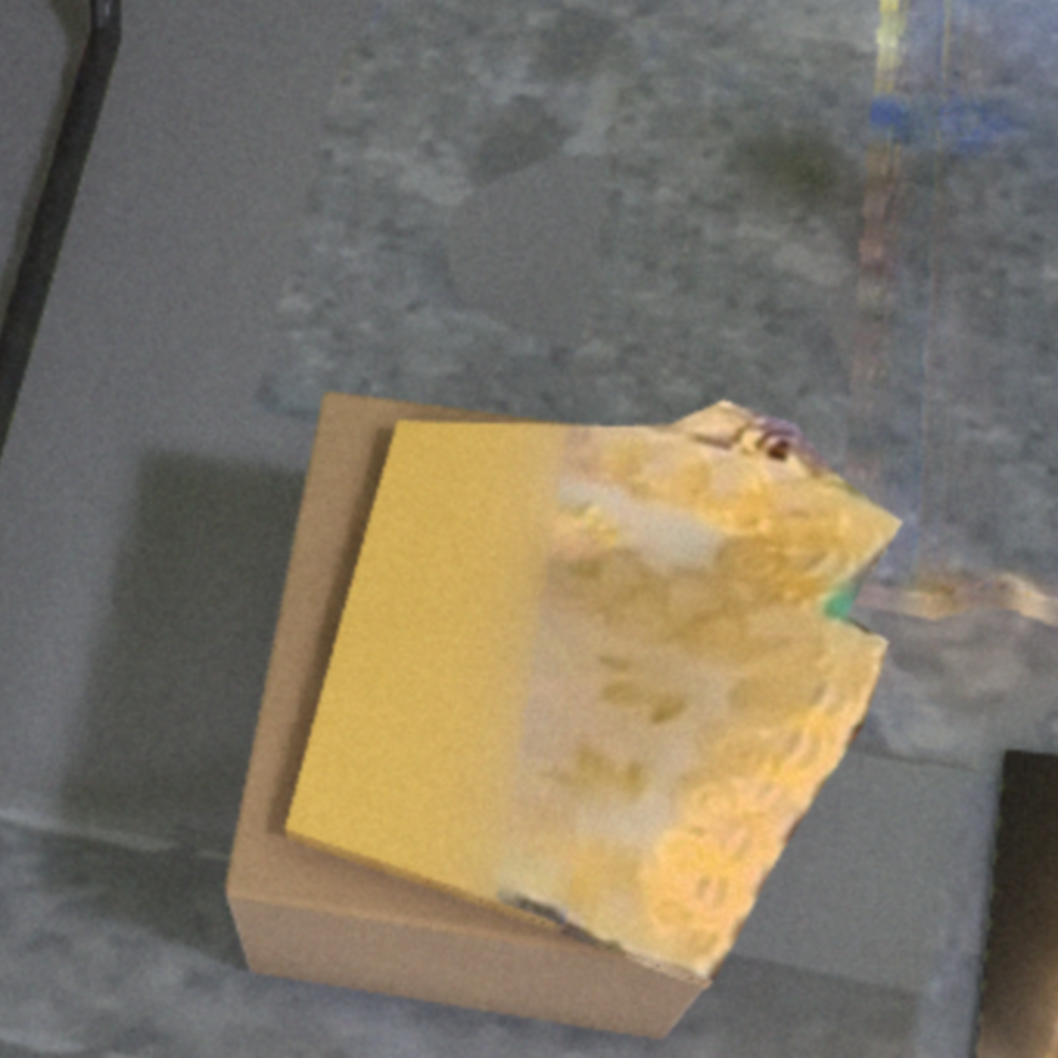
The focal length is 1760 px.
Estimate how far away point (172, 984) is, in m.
0.471
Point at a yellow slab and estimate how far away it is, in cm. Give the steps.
Location: (633, 776)
Edges: (355, 571), (855, 738)
Apparent size = sqrt((855 - 355)^2 + (738 - 571)^2) = 527 px
Physical size ≈ 12.3 cm
Depth = focal length * physical size / apparent size = 1760 * 12.3 / 527 = 41.1 cm
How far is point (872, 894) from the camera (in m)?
0.478
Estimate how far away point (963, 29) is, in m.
0.614
